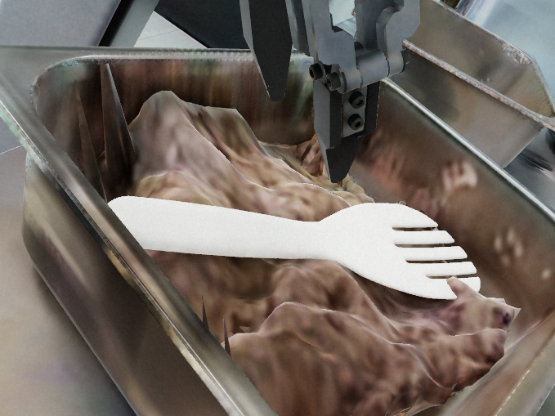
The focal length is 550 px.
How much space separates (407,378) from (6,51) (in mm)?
245

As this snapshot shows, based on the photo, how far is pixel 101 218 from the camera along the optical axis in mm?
197

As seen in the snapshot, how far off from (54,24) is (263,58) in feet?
1.654

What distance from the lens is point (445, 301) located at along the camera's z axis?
358 millimetres

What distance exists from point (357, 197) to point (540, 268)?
5.72 inches

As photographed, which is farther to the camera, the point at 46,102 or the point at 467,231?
the point at 467,231

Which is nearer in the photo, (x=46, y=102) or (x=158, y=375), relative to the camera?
(x=158, y=375)

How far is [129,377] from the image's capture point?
23.0 centimetres

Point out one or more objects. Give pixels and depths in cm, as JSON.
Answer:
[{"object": "white slotted spatula", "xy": [373, 249], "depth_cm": 36.0}]

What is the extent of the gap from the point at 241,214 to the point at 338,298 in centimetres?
7.1

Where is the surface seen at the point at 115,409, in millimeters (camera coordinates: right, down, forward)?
(-73, 91, 249)

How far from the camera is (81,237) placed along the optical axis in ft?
0.743

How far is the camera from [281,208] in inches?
13.70

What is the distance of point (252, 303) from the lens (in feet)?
0.938

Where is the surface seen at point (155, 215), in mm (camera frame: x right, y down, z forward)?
(-59, 4, 266)

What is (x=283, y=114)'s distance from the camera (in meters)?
0.437

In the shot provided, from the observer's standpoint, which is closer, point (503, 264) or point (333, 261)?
point (333, 261)

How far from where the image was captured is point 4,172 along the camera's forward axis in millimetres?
329
